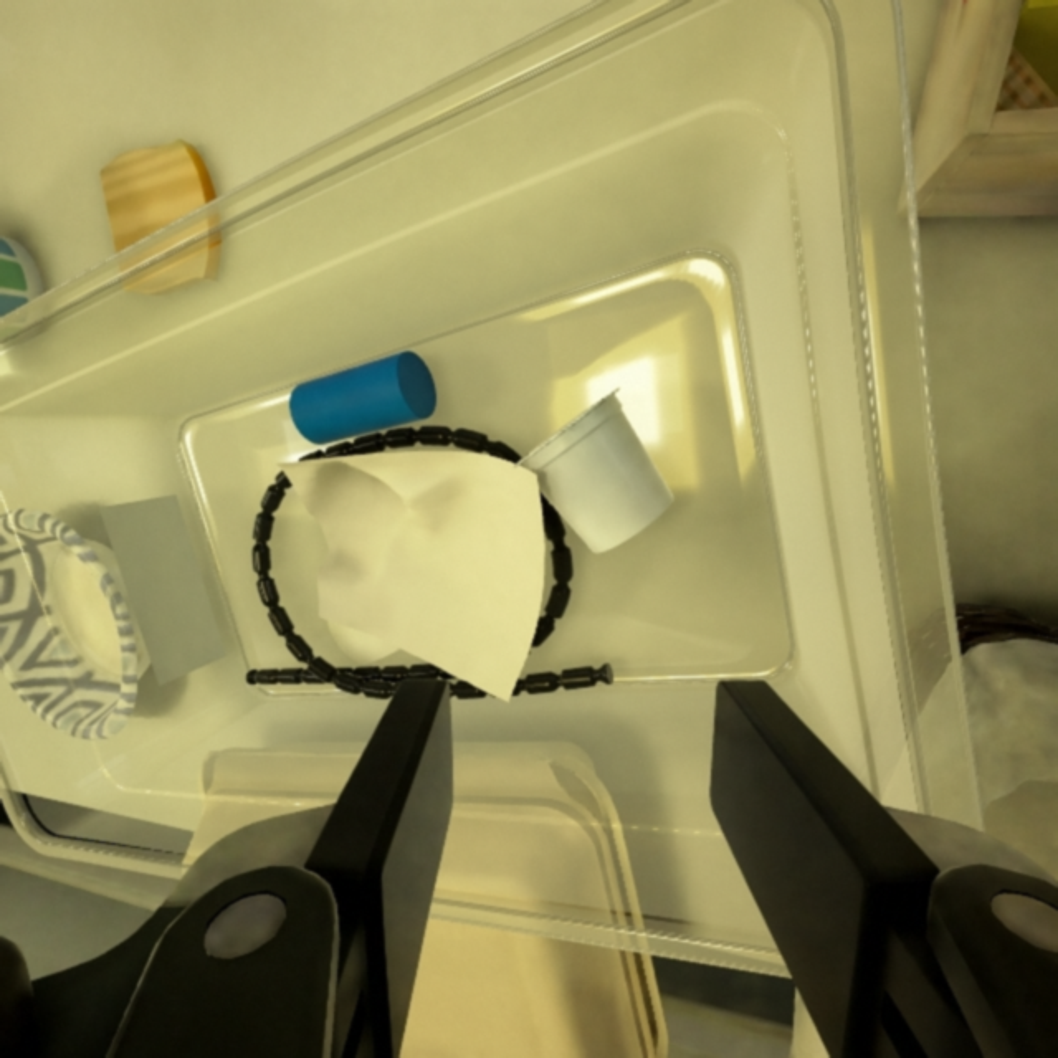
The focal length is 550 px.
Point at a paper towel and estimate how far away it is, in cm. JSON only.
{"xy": [445, 543], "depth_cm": 25.0}
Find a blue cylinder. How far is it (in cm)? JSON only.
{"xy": [374, 395], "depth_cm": 22.7}
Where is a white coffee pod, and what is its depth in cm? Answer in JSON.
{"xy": [602, 483], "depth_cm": 18.9}
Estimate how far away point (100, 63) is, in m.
0.279
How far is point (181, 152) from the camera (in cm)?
26.3
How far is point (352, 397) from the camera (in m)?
0.230
